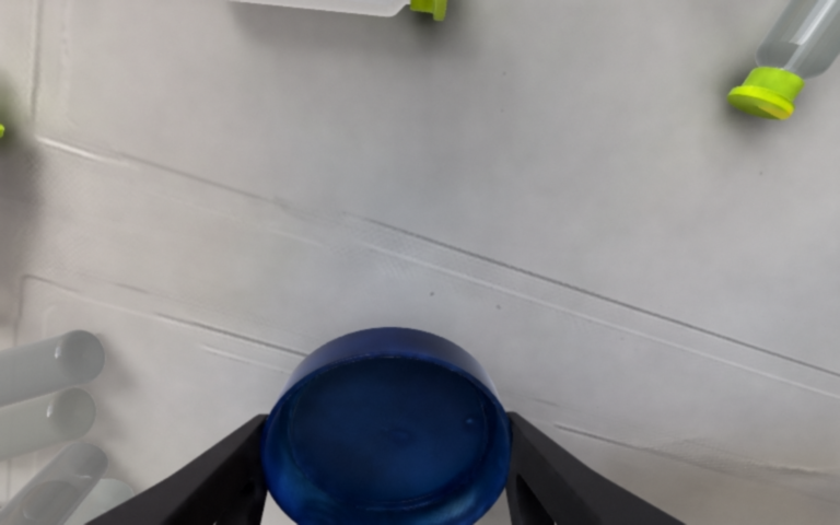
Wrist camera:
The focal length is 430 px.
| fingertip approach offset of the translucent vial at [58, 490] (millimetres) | 29 |
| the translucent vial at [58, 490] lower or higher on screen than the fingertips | lower |
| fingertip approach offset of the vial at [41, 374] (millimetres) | 34 |
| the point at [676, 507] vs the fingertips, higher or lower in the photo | lower |
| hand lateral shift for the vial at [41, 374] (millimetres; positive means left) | 112 |
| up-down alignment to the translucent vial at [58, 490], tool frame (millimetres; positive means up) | -47 |
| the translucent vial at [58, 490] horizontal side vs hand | left |
